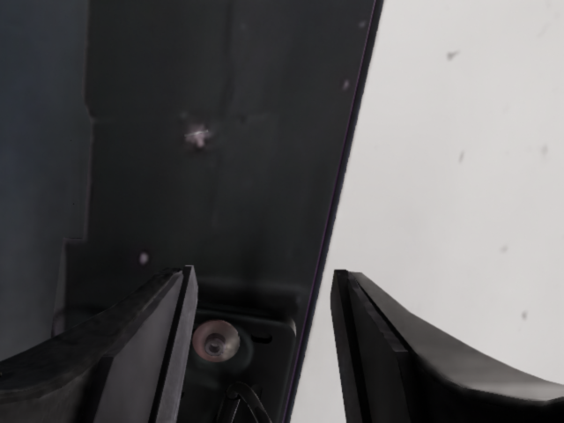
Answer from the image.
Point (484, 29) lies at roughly 23.6 cm from the camera.
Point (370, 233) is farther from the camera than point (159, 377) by 15.2 cm.
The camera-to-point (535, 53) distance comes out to 23.9 cm.
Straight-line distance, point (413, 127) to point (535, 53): 6.6 cm.
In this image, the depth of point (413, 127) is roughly 24.9 cm.
